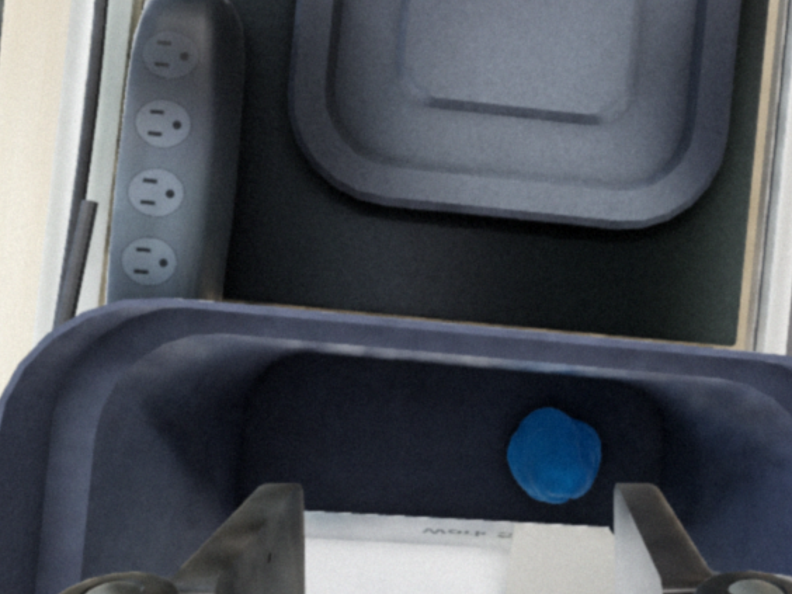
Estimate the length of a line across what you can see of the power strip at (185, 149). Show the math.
Actual size ≈ 7.4 cm
Endpoints: (119, 143), (238, 154)
Size in pixels = √((238 - 119)² + (154 - 143)²) = 120 px
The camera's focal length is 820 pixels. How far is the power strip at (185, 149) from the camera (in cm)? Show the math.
Depth = focal length × actual size / size in pixels = 820 × 7.4 / 120 = 50.6 cm
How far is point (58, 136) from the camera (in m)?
0.513
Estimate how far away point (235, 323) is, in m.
0.367
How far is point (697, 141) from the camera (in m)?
0.540
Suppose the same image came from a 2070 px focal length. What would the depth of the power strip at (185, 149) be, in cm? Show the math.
Depth = focal length × actual size / size in pixels = 2070 × 7.4 / 120 = 127.7 cm
